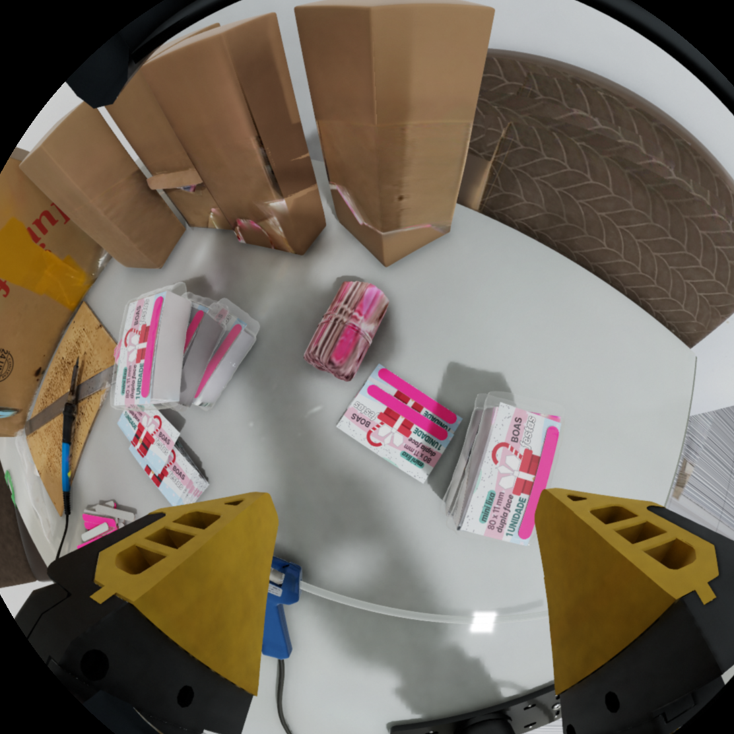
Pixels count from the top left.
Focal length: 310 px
Question: How far is the brown box at <146, 241> displaced vertically from the end effector's aim, in the end effector frame? Roughly is fine. Say it as you would aloud.
Answer: thirteen centimetres up

Question: Side offset from my fingertips to the bagged card pack at <144, 379>? Roughly is fine. Say it as you would aloud.
Answer: nineteen centimetres to the left

Question: Please give the horizontal and the vertical move that line up the jaws with the spot at <338, 144>. Roughly is fine. Say it as you would aloud.
Answer: five centimetres to the left, seventeen centimetres up

Question: how far is the brown box at <146, 241> off the gripper centerline, left or right? Roughly is fine. Say it as you would aloud.
Answer: thirty-two centimetres to the left

Question: how far do the fingers have to go forward to get to the bagged card pack at <144, 379>
Roughly is fine. Say it as you would aloud.
Answer: nine centimetres

Question: Tell me how far the end effector's fingertips are from the bagged pack at <498, 494>. Roughly is fine. Say it as you would aloud.
Answer: twelve centimetres

